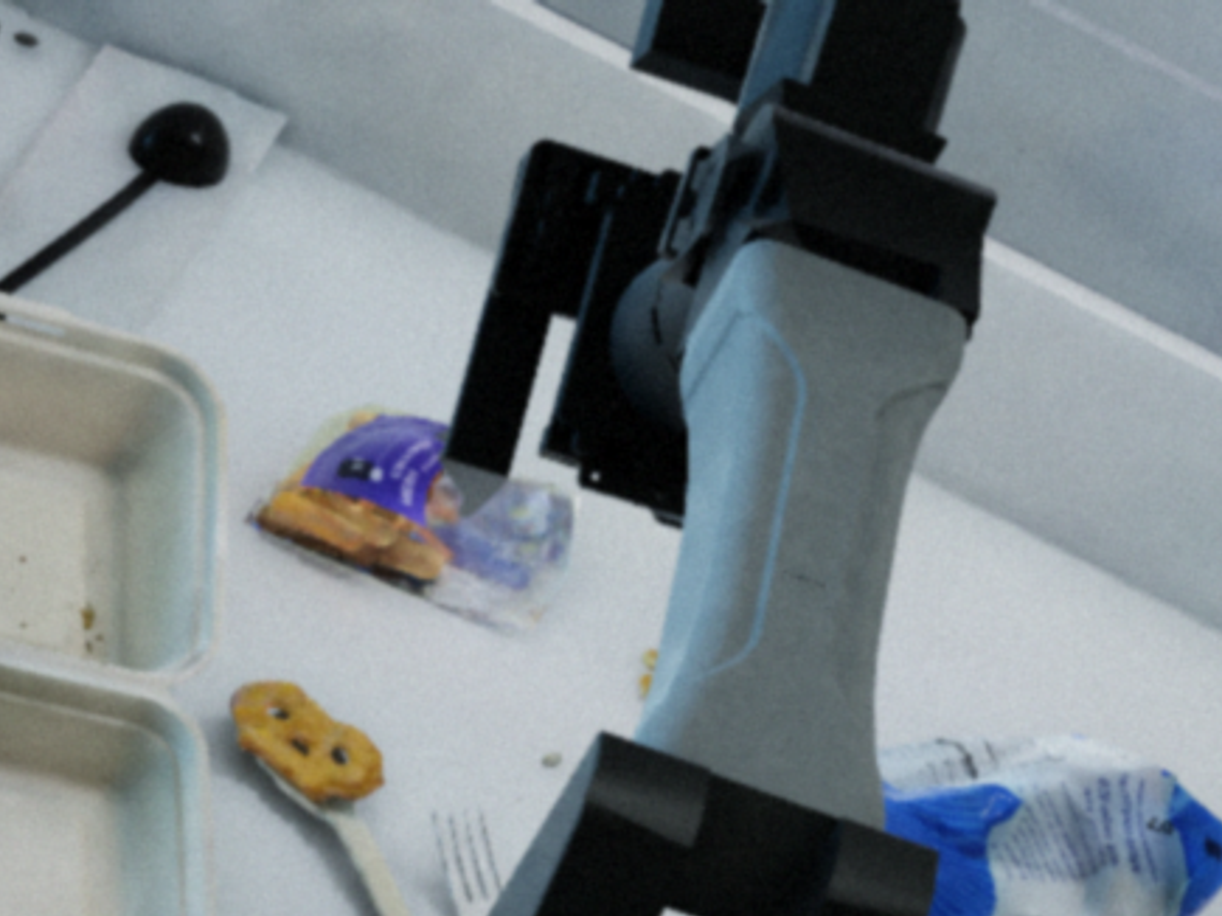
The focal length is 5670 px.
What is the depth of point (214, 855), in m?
1.930
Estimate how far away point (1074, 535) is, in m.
2.325
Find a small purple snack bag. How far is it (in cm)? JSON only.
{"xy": [375, 501], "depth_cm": 208.4}
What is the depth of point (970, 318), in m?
1.504
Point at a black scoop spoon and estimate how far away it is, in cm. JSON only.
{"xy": [195, 150], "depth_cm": 226.8}
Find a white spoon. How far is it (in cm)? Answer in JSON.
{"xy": [369, 852], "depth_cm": 194.7}
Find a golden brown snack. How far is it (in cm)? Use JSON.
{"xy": [352, 743], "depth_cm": 198.7}
